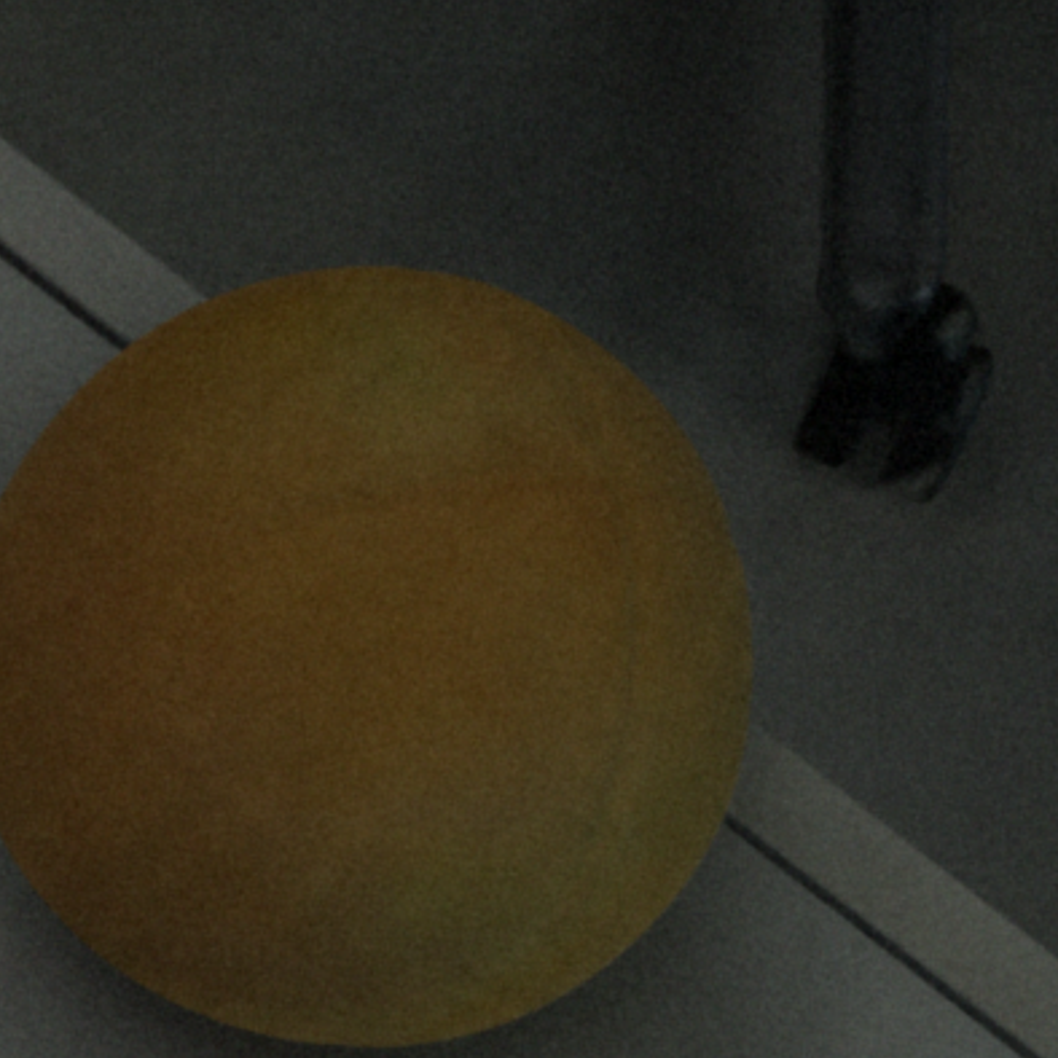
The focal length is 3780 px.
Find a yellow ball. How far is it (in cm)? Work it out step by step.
Position in the image: (280, 745)
Opposite edges: (83, 939), (641, 381)
Size in the image = √((641 - 83)² + (939 - 381)²) = 789 px
Real size ≈ 6.6 cm
Distance = focal length · real size / size in the image = 3780 · 6.6 / 789 = 31.6 cm
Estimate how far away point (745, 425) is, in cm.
130.9
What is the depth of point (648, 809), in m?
0.307
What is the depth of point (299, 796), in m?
0.297
